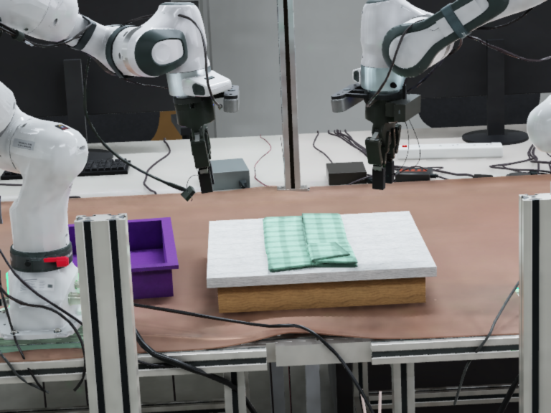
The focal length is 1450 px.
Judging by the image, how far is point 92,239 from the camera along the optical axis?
2259 mm

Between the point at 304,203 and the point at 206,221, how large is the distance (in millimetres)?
274

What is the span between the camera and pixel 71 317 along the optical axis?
8.789 feet

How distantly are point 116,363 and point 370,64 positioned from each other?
0.833 m

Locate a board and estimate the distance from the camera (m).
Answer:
(377, 247), 2.982 m

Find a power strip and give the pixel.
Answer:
(435,153)

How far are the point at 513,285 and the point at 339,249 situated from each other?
1.208ft

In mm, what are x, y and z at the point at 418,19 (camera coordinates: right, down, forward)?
(268, -350, 2718)

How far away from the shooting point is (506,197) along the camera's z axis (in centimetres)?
365.0

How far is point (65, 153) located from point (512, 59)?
6.594 feet

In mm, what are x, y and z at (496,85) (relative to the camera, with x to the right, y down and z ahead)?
(659, -360, 4318)

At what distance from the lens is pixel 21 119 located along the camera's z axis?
274.8 centimetres

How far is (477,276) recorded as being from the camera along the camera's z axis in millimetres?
3036

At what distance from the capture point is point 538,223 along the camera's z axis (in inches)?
89.46

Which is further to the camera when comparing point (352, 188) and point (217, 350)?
point (352, 188)

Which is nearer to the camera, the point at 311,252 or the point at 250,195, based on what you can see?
the point at 311,252

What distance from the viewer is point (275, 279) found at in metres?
2.828

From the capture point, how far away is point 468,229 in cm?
338.7

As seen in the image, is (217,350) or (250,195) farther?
(250,195)
